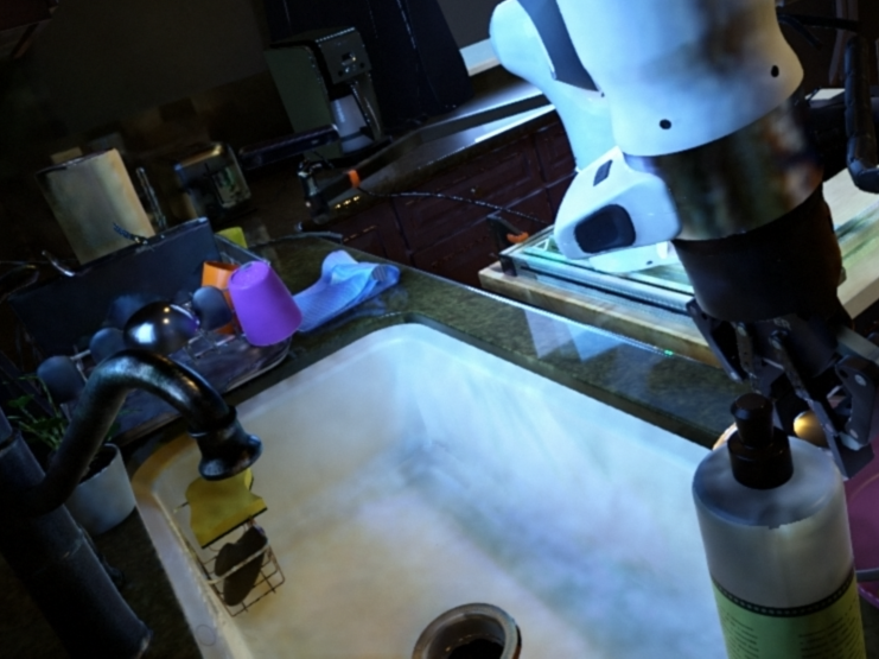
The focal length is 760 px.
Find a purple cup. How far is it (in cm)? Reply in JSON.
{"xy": [263, 296], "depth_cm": 92.1}
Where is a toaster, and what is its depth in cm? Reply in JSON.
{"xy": [218, 196], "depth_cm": 185.6}
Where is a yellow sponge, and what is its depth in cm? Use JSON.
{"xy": [208, 498], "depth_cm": 87.1}
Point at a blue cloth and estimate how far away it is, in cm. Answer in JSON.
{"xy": [337, 295], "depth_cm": 115.2}
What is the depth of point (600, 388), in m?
0.74
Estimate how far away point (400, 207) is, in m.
1.91
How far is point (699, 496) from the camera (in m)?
0.32
